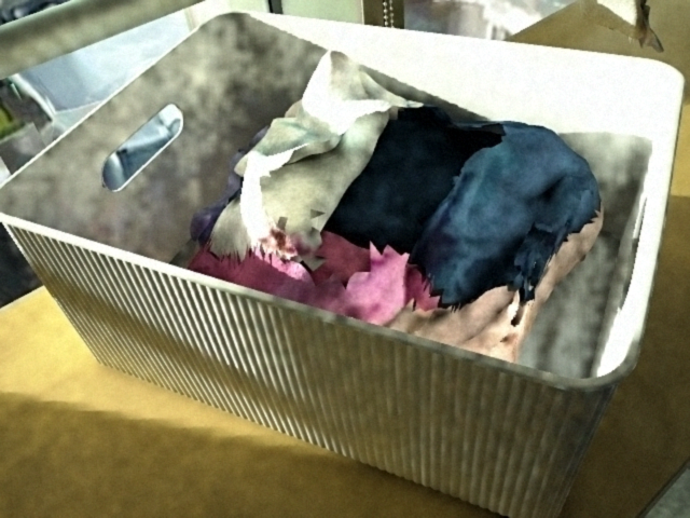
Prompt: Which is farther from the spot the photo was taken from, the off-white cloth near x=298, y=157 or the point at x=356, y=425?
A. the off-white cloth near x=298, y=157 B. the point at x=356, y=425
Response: A

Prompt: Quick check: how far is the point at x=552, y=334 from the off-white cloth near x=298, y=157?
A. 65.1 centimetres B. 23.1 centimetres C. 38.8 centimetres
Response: B

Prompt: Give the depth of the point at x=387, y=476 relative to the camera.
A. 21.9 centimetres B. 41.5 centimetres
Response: B

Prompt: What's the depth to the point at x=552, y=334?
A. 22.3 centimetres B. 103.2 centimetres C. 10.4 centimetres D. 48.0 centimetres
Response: D

